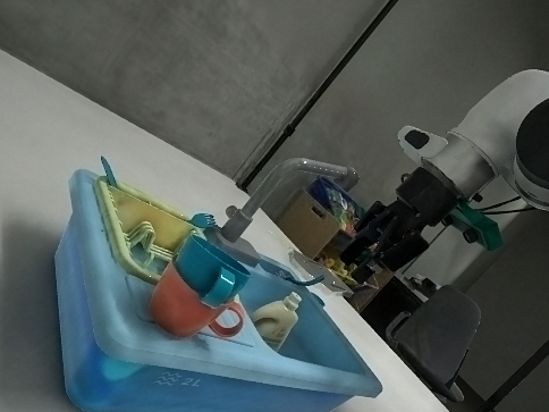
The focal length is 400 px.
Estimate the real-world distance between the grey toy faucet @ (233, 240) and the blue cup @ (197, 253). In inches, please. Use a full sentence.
Measured in 3D, the distance from the grey toy faucet @ (233, 240) to the blue cup @ (197, 253) is 10.0 inches.
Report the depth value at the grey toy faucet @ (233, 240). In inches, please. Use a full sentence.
The grey toy faucet @ (233, 240) has a depth from the camera of 21.0 inches.
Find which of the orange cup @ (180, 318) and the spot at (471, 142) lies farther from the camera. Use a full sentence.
As for the orange cup @ (180, 318) and the spot at (471, 142), the farther away is the spot at (471, 142).
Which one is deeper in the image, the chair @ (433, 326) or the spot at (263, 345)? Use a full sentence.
Comparing the chair @ (433, 326) and the spot at (263, 345), the more distant object is the chair @ (433, 326).
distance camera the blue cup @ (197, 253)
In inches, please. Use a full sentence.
Along the camera's viewing axis, the blue cup @ (197, 253) is 11.1 inches out.
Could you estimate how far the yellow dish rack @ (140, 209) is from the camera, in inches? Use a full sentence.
The depth at the yellow dish rack @ (140, 209) is 18.4 inches.
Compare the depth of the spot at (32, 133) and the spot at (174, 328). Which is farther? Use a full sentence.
As for the spot at (32, 133) and the spot at (174, 328), the farther away is the spot at (32, 133).
